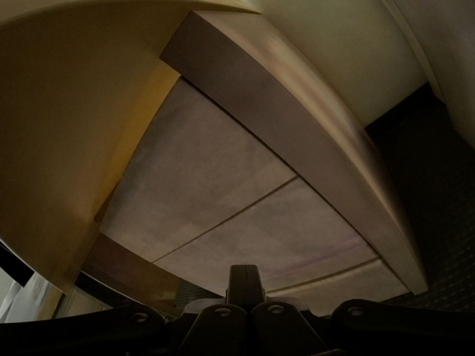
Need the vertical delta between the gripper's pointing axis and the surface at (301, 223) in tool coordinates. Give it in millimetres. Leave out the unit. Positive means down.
-4
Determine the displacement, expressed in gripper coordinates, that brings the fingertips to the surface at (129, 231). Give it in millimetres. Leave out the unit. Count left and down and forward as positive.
[+198, +32, +267]
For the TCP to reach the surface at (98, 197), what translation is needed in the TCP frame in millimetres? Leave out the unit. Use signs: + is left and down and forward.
[+227, -31, +211]
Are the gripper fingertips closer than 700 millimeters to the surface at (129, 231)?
yes
